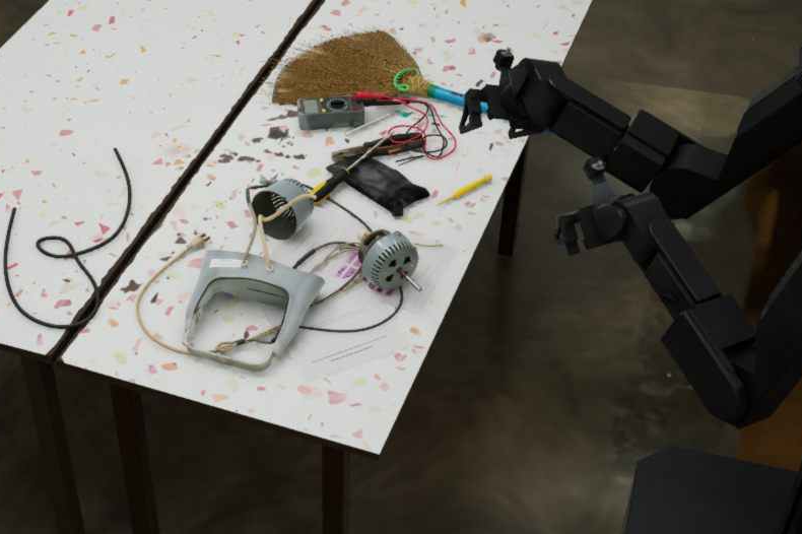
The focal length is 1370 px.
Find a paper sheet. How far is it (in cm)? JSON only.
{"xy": [316, 353], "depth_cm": 230.3}
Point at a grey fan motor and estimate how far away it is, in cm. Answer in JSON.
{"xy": [391, 264], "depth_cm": 237.0}
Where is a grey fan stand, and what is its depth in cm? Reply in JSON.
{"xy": [280, 283], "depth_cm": 232.6}
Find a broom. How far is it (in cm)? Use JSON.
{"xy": [319, 73], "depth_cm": 289.6}
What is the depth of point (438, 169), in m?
2.673
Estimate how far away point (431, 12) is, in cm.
309.7
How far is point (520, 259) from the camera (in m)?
3.587
